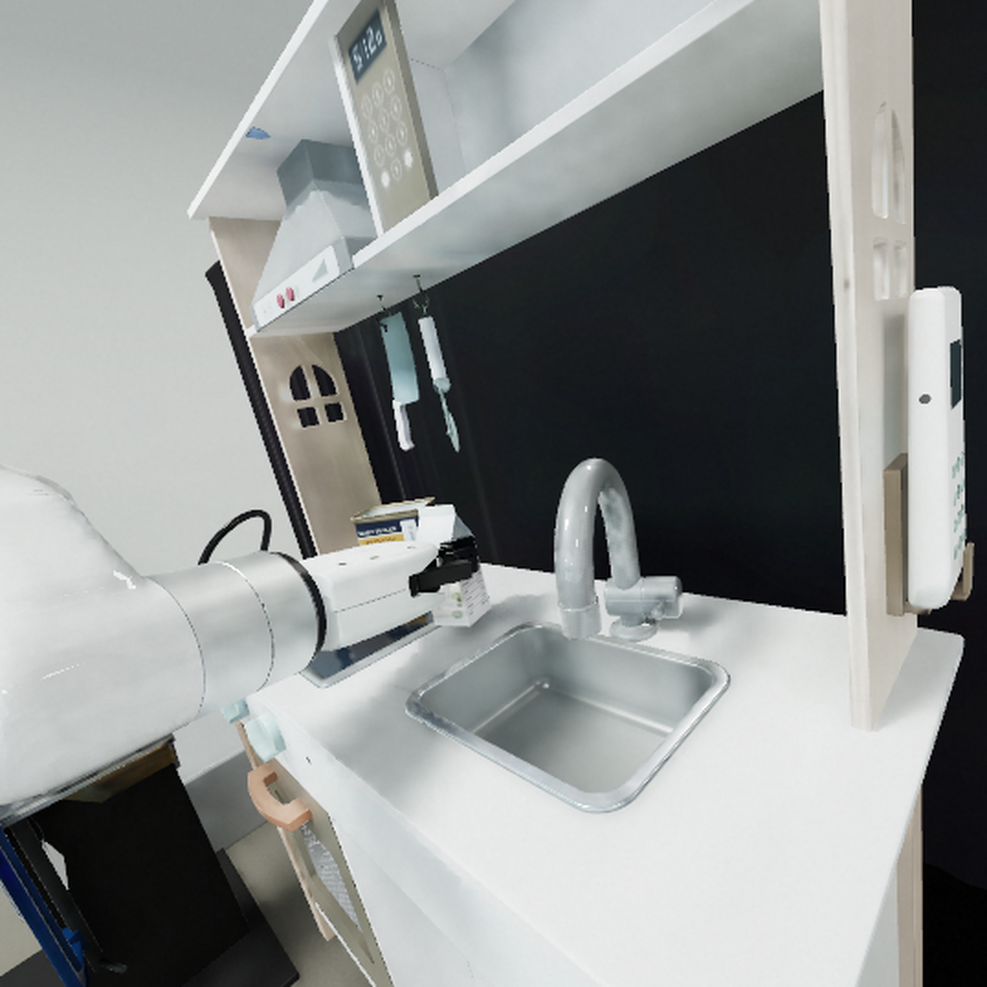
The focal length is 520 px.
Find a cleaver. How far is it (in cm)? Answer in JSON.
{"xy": [397, 349], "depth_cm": 55.0}
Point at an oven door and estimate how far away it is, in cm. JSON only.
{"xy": [347, 920], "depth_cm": 61.1}
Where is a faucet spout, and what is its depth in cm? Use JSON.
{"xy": [571, 529], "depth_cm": 27.9}
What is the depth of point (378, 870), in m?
0.410
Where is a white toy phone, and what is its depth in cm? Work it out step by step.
Location: (934, 309)
Edge pixels: (936, 288), (936, 608)
Apparent size = 608 - 288 = 320 px
Real size: about 14.3 cm
Depth = focal length * real size / apparent size = 520 * 14.3 / 320 = 23.2 cm
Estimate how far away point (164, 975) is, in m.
0.683
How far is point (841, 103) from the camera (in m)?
0.190
